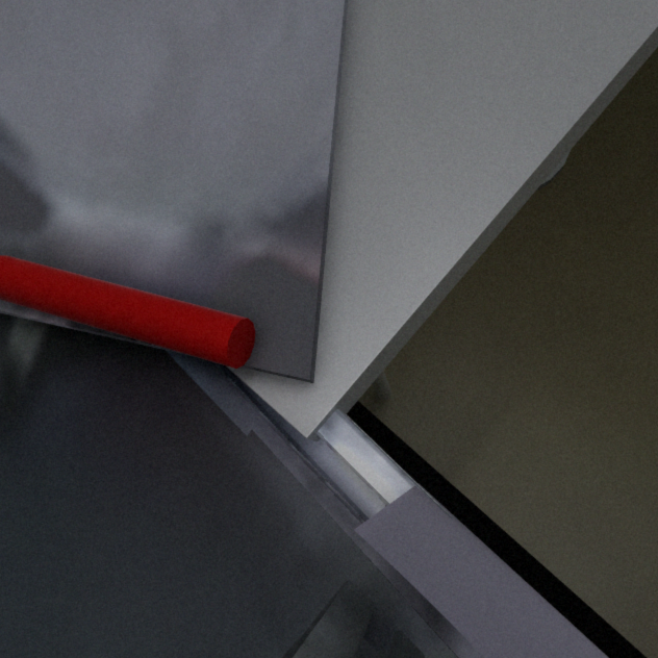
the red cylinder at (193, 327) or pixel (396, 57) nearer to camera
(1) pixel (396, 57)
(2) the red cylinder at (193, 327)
(2)

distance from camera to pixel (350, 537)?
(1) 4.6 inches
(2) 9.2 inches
(1)

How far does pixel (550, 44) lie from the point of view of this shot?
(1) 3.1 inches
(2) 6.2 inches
(2)

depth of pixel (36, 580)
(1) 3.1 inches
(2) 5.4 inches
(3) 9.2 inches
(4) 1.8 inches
(2)

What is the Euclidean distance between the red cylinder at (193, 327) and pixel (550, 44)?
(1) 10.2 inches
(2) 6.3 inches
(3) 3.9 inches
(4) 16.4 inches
(2)

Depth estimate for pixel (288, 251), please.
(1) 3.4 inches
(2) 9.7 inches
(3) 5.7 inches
(3)

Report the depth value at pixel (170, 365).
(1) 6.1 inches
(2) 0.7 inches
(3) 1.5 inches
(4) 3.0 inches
(1)

